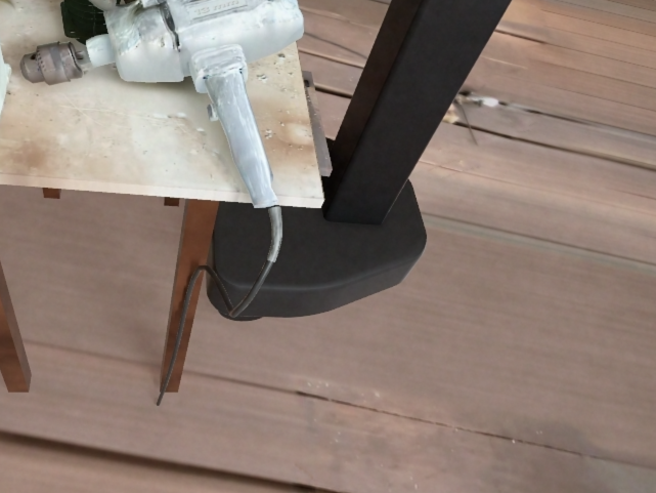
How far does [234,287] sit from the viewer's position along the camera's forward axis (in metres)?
1.35

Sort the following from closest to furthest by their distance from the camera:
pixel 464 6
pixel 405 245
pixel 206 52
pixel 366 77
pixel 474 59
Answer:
pixel 206 52 < pixel 464 6 < pixel 474 59 < pixel 366 77 < pixel 405 245

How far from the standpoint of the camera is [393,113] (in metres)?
1.26

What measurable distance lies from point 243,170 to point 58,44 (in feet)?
0.98

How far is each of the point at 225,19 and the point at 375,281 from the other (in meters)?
0.92

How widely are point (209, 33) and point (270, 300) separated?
79.2 cm

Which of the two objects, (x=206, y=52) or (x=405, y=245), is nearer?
(x=206, y=52)

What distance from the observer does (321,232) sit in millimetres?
1511

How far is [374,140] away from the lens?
4.333 feet

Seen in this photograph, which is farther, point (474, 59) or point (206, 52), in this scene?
point (474, 59)

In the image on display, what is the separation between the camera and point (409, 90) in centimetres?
121.8

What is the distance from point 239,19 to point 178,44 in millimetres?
84

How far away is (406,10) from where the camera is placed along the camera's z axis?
112.3 cm

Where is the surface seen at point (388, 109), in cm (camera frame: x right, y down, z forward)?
(12.5, -28.8, 125.0)

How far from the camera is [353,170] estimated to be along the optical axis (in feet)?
4.57

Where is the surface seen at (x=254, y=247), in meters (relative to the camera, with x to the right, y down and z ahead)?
(-0.180, 0.003, 1.421)

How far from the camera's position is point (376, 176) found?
55.94 inches
